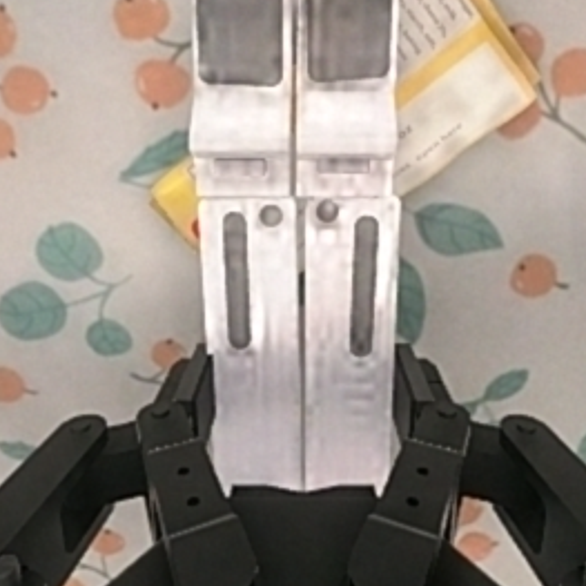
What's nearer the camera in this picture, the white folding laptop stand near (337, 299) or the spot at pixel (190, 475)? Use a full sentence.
Of the white folding laptop stand near (337, 299) and the spot at pixel (190, 475), the one in front from the camera's view is the spot at pixel (190, 475).
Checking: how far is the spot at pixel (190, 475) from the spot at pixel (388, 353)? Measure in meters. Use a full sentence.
A straight line from the spot at pixel (190, 475) to the spot at pixel (388, 353) would be 0.080 m long.
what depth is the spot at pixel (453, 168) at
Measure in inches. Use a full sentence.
The spot at pixel (453, 168) lies at roughly 9.0 in from the camera.
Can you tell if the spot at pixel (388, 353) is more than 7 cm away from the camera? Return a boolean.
true
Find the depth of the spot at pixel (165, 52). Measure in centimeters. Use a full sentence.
Along the camera's viewing axis, the spot at pixel (165, 52) is 21.3 cm out.
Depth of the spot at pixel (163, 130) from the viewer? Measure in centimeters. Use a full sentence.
The range from the camera to the spot at pixel (163, 130) is 22.6 cm.
